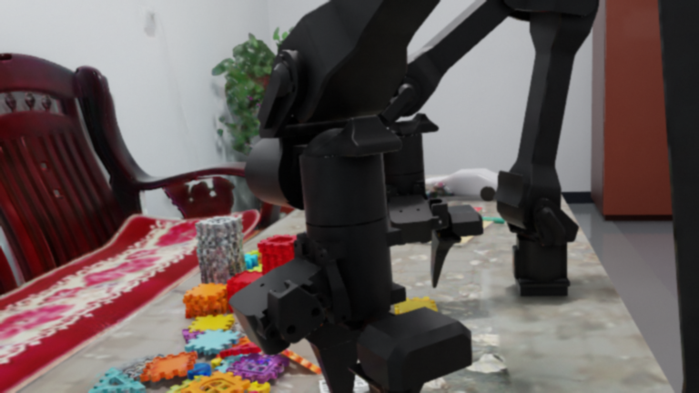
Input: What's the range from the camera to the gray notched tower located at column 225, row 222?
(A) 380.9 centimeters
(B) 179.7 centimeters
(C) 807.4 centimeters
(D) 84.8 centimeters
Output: (D) 84.8 centimeters
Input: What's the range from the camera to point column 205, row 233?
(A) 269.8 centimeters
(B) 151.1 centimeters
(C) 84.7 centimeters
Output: (C) 84.7 centimeters
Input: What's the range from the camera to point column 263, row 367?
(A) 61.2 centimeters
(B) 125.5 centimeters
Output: (A) 61.2 centimeters
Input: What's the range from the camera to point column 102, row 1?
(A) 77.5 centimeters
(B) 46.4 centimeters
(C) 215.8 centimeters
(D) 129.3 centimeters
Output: (C) 215.8 centimeters
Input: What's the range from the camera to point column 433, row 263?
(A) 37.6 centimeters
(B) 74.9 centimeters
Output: (B) 74.9 centimeters
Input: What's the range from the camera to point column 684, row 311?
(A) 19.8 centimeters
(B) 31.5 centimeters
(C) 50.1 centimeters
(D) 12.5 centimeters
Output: (A) 19.8 centimeters
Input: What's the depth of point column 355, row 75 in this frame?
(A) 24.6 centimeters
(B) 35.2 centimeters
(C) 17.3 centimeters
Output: (B) 35.2 centimeters
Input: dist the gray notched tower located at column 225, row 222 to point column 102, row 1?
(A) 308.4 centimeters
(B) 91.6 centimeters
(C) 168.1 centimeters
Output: (C) 168.1 centimeters
